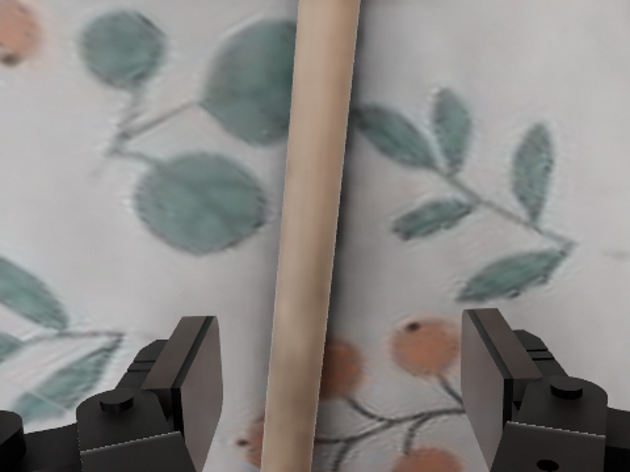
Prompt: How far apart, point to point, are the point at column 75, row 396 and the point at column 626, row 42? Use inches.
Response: Estimated: 7.5 in.

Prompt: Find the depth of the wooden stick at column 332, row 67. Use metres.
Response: Looks like 0.187 m.

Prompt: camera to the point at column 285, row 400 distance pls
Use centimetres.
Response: Depth: 21.1 cm.

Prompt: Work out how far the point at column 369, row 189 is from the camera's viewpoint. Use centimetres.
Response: Somewhere near 21.0 cm.

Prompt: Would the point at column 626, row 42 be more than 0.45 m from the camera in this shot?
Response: no

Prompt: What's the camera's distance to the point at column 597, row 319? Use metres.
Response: 0.218 m.

